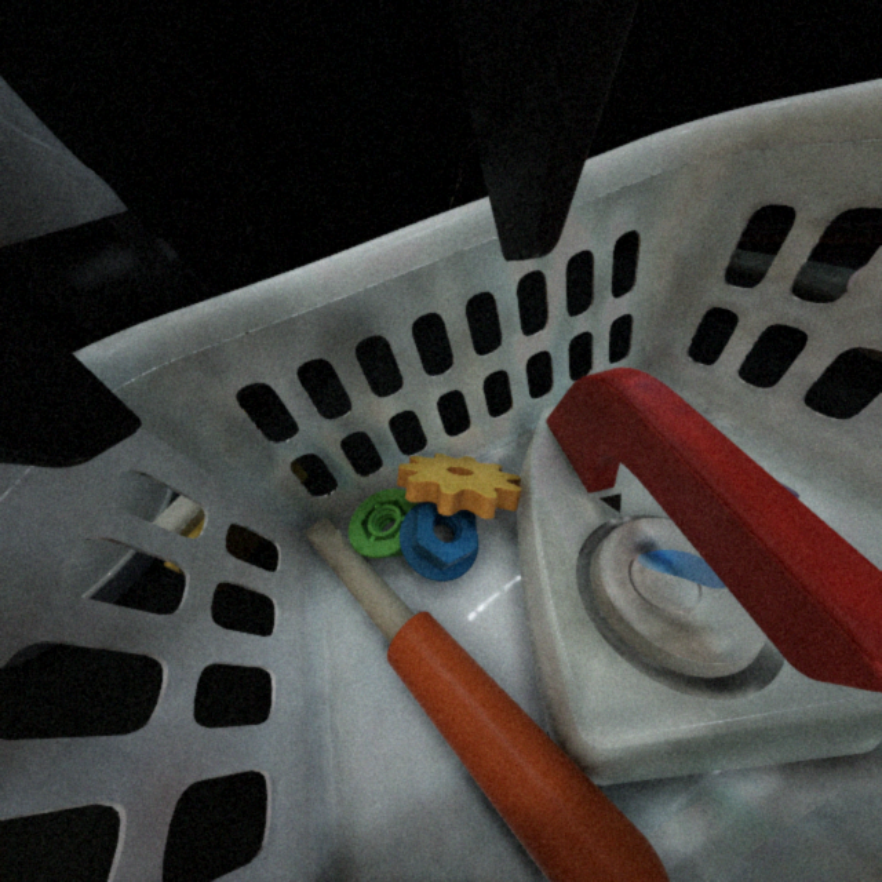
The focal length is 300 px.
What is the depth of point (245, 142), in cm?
33.5
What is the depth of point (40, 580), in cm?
6.2
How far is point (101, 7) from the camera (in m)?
0.273
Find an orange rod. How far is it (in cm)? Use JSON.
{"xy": [587, 837], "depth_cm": 6.2}
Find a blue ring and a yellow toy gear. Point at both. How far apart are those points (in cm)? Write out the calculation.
Blue ring: at (434, 567), depth ≈ 11.9 cm
Yellow toy gear: at (443, 472), depth ≈ 13.0 cm
Offset across the image ≈ 3.7 cm
Depth offset = 13.0 - 11.9 = 1.1 cm
Total distance = √(offset across the image² + depth offset²) = √(3.7² + 1.1²) = 3.9 cm
